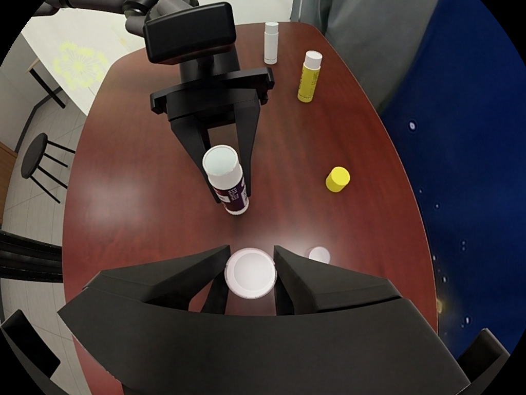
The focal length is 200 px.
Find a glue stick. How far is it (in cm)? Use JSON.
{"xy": [227, 181], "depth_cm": 12.8}
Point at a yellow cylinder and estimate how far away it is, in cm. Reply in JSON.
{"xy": [334, 184], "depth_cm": 23.8}
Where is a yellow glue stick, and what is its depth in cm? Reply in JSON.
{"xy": [308, 86], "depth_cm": 27.1}
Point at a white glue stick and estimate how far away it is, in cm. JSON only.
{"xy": [269, 45], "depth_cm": 29.9}
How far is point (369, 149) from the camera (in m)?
0.278
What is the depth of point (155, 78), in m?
0.338
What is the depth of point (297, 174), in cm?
26.3
